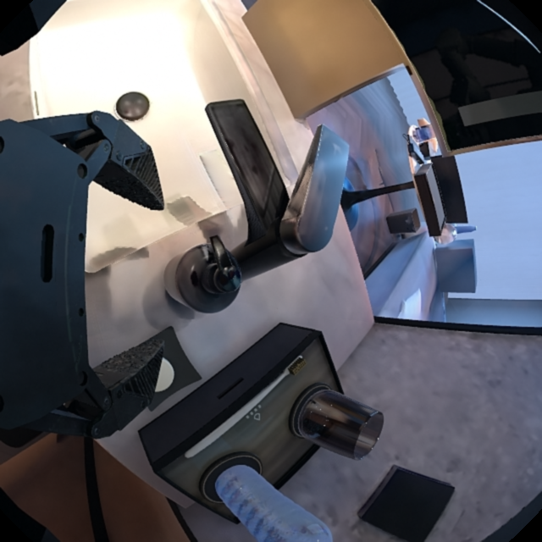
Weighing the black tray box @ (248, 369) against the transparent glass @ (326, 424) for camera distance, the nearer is the transparent glass.
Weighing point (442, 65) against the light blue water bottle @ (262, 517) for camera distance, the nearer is the light blue water bottle @ (262, 517).
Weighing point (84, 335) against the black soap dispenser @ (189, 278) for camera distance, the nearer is point (84, 335).
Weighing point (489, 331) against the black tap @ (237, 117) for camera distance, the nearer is the black tap @ (237, 117).
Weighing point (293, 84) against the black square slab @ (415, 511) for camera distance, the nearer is the black square slab @ (415, 511).
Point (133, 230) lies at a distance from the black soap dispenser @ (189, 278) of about 178 mm.
